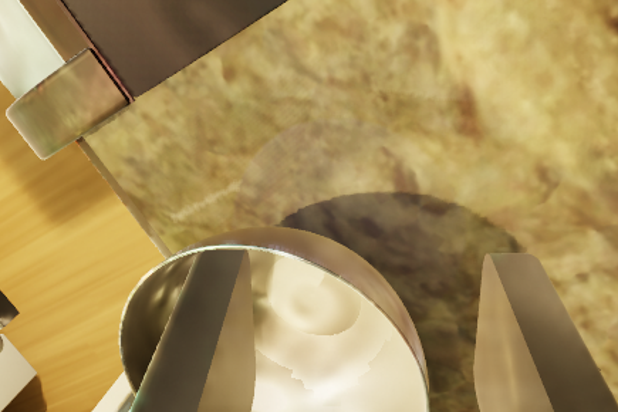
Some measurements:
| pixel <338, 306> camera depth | 310 mm |
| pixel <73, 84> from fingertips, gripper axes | Left 115 mm / down 24 mm / forward 204 mm |
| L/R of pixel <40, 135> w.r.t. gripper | Left |
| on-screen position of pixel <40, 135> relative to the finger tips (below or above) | Above |
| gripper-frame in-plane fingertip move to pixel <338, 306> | Left 6 mm / down 120 mm |
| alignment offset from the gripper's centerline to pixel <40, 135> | Left 138 mm / down 50 mm |
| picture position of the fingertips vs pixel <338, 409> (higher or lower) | Higher |
